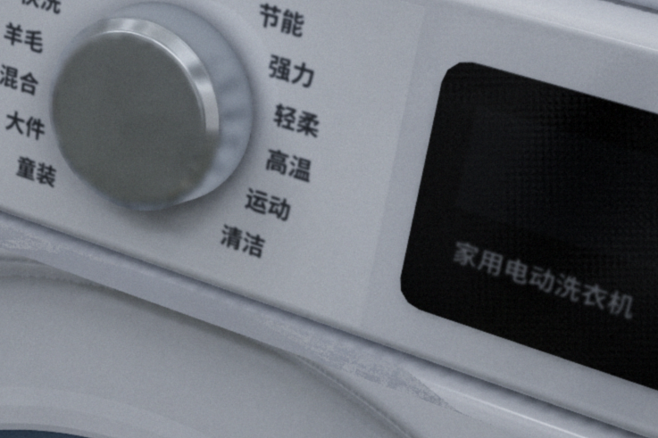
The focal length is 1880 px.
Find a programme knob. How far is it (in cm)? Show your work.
Pixel: (170, 109)
Edge pixels: (117, 9), (182, 202)
Apparent size = √((182 - 117)² + (202 - 9)²) = 204 px
Real size ≈ 6.3 cm
Depth = focal length × real size / apparent size = 1880 × 6.3 / 204 = 58.1 cm
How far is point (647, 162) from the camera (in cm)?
53.2
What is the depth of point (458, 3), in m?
0.55
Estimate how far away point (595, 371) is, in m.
0.56
